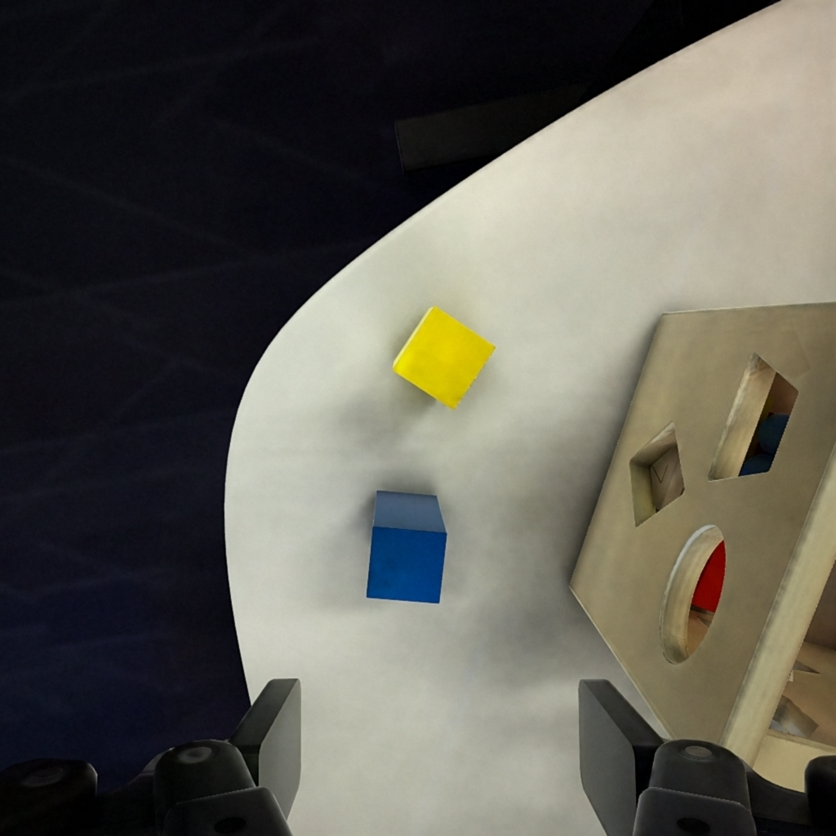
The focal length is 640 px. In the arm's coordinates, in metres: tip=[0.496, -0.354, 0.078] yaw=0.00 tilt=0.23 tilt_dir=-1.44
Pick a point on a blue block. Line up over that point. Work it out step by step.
Blue block: at (406, 569)
Spot straight below the gripper: (421, 548)
Error right in the image ~ -0.005 m
Error up in the image ~ -0.009 m
Image right, in the arm's axes = (cos(yaw), sin(yaw)) = (cos(0.00), sin(0.00)) = (1.000, 0.000)
Image up, in the arm's axes = (-sin(yaw), cos(yaw)) = (0.000, 1.000)
Move = error right * image right + error up * image up = -0.005 * (1.000, 0.000) + (-0.009) * (0.000, 1.000) = (-0.005, -0.009) m
Goal = tip + move = (0.496, -0.354) + (-0.005, -0.009) = (0.491, -0.363) m
Length of the move = sqrt((-0.005)**2 + (-0.009)**2) = 0.010 m
Lined up to begin with (within 0.02 m)? 0.010 < 0.02, so yes
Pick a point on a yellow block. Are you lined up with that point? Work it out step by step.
Yellow block: at (433, 366)
Spot straight below the gripper: (421, 548)
Error right in the image ~ 0.005 m
Error up in the image ~ 0.071 m
Image right, in the arm's axes = (cos(yaw), sin(yaw)) = (cos(0.00), sin(0.00)) = (1.000, 0.000)
Image up, in the arm's axes = (-sin(yaw), cos(yaw)) = (0.000, 1.000)
Move = error right * image right + error up * image up = 0.005 * (1.000, 0.000) + 0.071 * (0.000, 1.000) = (0.005, 0.071) m
Goal = tip + move = (0.496, -0.354) + (0.005, 0.071) = (0.501, -0.283) m
Length of the move = sqrt(0.005**2 + 0.071**2) = 0.071 m
Lined up (within 0.02 m)? 0.071 >= 0.02, so no
